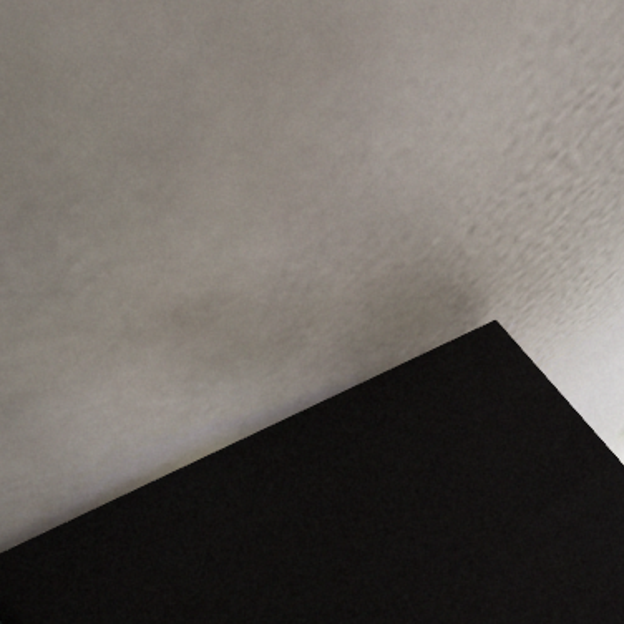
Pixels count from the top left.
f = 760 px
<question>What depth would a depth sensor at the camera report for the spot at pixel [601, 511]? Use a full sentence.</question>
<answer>Along the camera's viewing axis, the spot at pixel [601, 511] is 28.4 cm out.</answer>
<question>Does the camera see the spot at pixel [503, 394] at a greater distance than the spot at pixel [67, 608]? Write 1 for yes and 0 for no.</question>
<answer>1</answer>
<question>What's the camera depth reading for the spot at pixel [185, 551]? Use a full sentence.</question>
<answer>Along the camera's viewing axis, the spot at pixel [185, 551] is 27.7 cm out.</answer>
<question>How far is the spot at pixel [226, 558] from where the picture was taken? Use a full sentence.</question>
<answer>In camera coordinates, the spot at pixel [226, 558] has a depth of 27.5 cm.</answer>
